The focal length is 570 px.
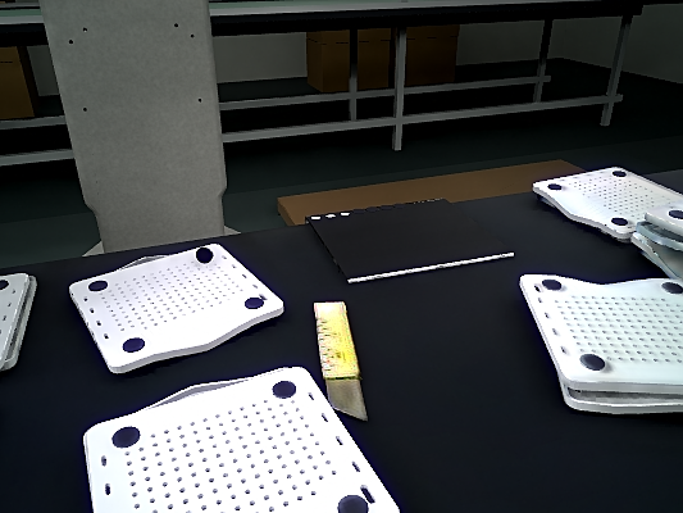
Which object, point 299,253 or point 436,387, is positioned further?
point 299,253

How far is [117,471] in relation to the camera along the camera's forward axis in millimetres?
230

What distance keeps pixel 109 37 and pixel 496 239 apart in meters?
0.502

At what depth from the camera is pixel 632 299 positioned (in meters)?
0.340

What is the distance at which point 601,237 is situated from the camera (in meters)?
0.451

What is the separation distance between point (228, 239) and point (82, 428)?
209 millimetres

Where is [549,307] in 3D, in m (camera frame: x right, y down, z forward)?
(0.119, 0.029, 0.330)

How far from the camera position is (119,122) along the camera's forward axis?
69.8cm

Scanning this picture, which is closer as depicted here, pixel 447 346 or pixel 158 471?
pixel 158 471

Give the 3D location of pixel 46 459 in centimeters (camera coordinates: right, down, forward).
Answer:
(-13.2, 9.1, 25.2)

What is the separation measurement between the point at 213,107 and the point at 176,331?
0.474m

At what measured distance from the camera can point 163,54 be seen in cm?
68.1

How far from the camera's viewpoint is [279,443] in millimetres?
244

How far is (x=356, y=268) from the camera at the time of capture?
39.9cm

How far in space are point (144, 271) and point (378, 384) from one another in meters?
0.181

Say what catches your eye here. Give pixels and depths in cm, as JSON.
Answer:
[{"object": "white plate", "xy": [154, 291], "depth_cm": 35.7}, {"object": "yellow utility knife", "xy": [345, 386], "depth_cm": 29.2}, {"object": "white perforated cover", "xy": [678, 330], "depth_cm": 31.2}]

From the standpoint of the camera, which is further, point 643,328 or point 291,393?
point 643,328

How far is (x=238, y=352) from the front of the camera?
322mm
